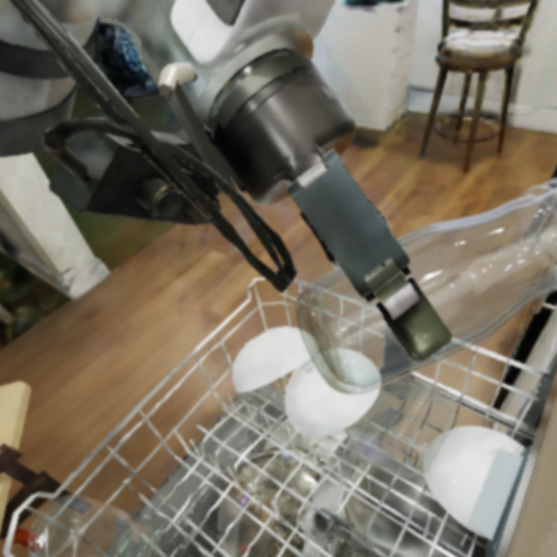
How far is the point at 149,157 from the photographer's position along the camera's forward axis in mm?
143

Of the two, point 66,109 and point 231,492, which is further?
point 231,492

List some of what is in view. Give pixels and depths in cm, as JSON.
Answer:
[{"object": "clear glass container", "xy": [101, 534], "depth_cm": 45.9}, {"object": "bowl", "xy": [272, 355], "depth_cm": 63.8}]

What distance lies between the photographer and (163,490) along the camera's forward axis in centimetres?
97.3

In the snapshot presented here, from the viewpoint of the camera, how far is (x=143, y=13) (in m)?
0.21

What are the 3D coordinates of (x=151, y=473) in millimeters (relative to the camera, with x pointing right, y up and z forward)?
(-394, -610, 1238)

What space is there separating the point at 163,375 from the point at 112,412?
0.21m

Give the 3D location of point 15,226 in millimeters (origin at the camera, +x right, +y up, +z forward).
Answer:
(-1110, 217, 1748)

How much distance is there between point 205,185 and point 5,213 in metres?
1.80

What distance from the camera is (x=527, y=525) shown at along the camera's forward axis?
0.25 metres

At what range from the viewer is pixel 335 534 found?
22.08 inches

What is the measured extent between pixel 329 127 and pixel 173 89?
0.09 metres

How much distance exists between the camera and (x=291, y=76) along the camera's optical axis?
20.7 centimetres

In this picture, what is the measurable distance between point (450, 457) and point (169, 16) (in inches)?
21.62

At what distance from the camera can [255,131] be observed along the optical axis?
0.21 meters

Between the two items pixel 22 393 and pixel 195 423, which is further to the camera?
pixel 195 423

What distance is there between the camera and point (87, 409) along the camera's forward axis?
144.2 cm

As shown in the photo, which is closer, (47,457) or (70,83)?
(70,83)
